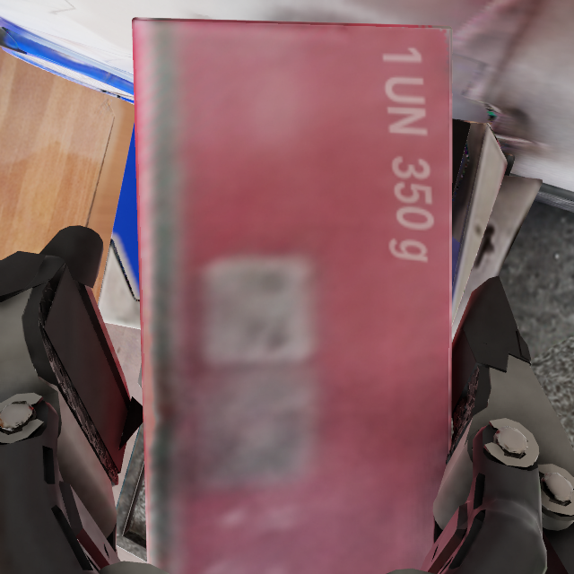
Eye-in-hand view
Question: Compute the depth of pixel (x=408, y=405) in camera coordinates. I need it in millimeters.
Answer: 106

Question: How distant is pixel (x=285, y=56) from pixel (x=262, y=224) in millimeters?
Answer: 37

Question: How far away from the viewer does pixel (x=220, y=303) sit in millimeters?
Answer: 106

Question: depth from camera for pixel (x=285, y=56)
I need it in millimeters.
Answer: 102

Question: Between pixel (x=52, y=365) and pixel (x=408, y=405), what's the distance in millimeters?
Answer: 74

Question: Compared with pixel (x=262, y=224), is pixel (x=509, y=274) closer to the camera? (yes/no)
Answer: no

